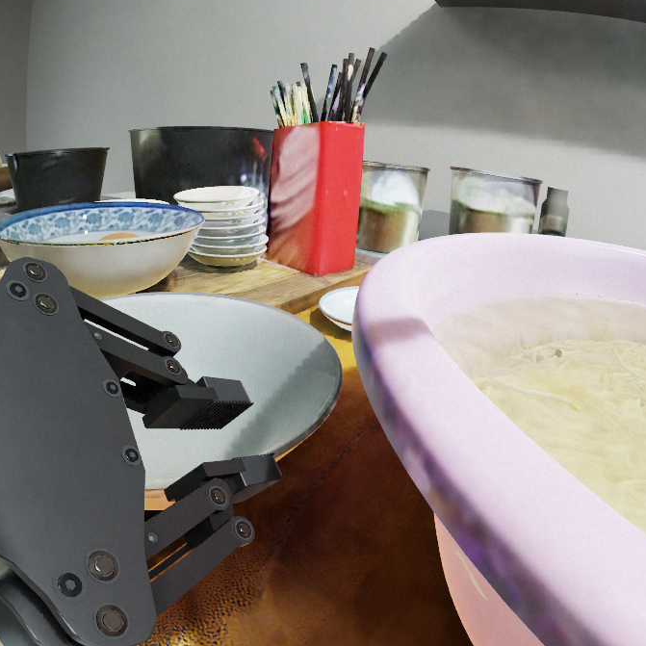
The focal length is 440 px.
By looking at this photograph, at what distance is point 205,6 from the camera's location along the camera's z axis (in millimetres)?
1320

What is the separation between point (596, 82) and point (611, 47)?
4.16 inches

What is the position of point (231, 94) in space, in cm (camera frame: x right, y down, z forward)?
(-31.0, -81.9, 138.9)

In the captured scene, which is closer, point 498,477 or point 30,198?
point 498,477

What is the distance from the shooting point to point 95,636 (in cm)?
5.0

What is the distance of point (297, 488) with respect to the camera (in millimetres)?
202

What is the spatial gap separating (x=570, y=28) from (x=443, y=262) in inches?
42.51

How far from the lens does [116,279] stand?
301 millimetres

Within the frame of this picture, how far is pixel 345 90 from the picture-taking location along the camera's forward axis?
1.449ft

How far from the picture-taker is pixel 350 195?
47.9cm

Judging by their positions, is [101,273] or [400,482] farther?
[101,273]

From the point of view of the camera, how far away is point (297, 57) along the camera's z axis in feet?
3.98

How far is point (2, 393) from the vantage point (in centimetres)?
6.4

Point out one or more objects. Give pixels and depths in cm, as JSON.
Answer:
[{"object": "red chopstick holder", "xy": [293, 226], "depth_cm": 48.1}]

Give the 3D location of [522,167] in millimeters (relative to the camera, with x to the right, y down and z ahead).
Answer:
(520, -380, 990)

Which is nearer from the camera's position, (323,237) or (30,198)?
(323,237)

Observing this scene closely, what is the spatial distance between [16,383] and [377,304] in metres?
0.09

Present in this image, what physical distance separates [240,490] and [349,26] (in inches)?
53.24
